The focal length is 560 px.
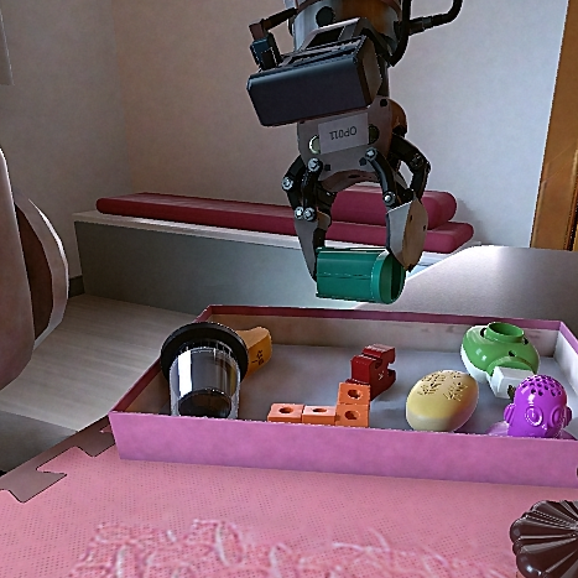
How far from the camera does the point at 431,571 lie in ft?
0.774

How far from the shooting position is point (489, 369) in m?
0.387

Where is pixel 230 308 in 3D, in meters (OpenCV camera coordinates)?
(-0.049, 0.019, 0.494)

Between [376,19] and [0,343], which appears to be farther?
[376,19]

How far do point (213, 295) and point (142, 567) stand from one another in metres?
2.036

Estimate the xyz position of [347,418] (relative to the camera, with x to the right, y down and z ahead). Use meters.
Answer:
(0.034, 0.077, 0.325)

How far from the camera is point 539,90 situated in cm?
187.9

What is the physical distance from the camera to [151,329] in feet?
7.132

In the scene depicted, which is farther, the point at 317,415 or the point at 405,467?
the point at 317,415

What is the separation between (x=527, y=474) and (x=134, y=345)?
185.3 cm

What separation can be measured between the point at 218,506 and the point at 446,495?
12.1 centimetres

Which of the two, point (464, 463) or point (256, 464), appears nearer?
point (464, 463)

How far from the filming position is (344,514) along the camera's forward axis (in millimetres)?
276

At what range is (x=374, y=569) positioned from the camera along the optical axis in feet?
0.783

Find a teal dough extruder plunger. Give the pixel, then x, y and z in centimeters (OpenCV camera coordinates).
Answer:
(342,279), at (3.8, -0.6, 40.3)

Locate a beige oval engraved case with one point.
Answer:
(435,401)

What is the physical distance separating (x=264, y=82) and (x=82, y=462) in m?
0.235

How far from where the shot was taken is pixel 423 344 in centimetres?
47.0

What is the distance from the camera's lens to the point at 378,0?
1.300ft
